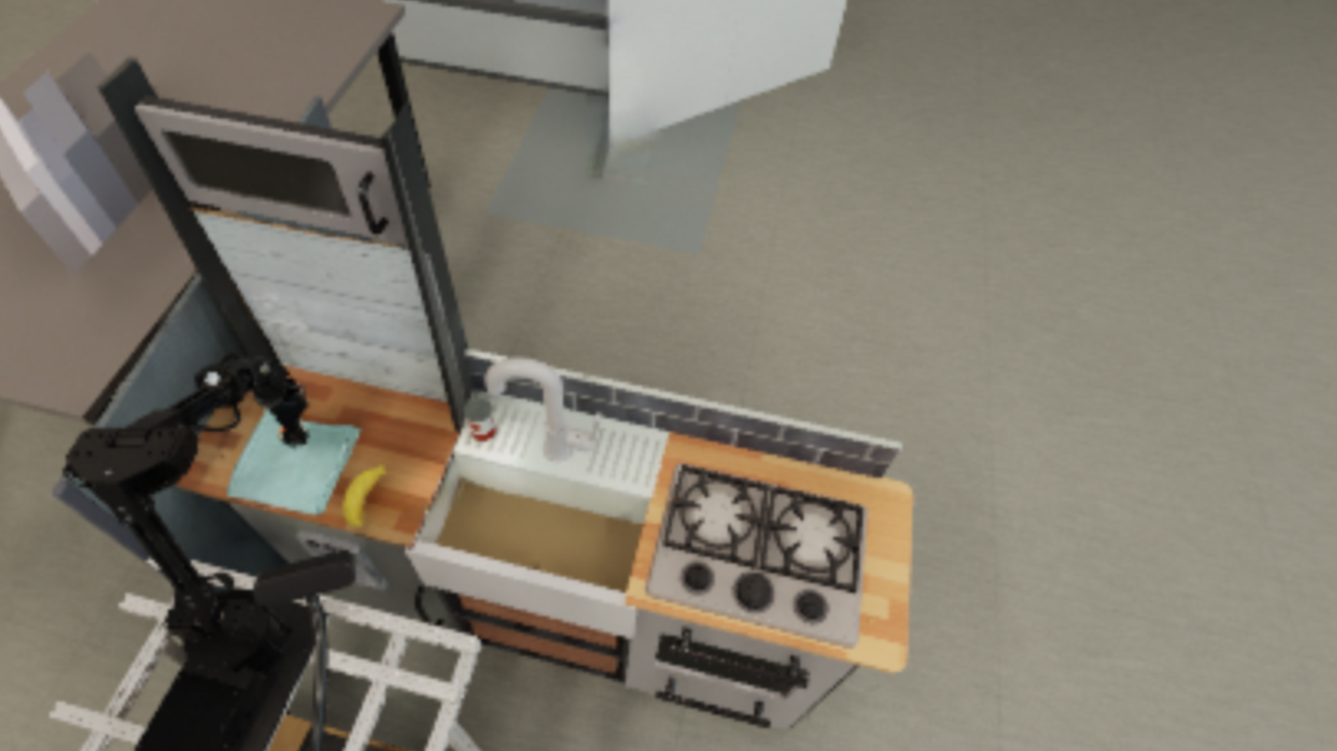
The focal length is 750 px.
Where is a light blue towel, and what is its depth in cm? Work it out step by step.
Pixel: (278, 466)
Endpoints: (243, 450), (341, 472)
Apparent size = sqrt((341 - 243)**2 + (472 - 450)**2) = 100 px
Real size ~ 15.7 cm
Depth = focal length * real size / apparent size = 750 * 15.7 / 100 = 117.8 cm
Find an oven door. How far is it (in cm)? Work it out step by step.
Pixel: (768, 690)
Endpoints: (629, 649), (819, 698)
Apparent size = sqrt((819 - 629)**2 + (698 - 649)**2) = 196 px
Real size ~ 31.2 cm
Depth = focal length * real size / apparent size = 750 * 31.2 / 196 = 119.4 cm
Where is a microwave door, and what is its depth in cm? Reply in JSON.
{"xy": [265, 176], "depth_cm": 89.1}
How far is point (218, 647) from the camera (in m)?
0.887
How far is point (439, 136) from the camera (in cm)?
241.8
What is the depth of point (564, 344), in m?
1.950
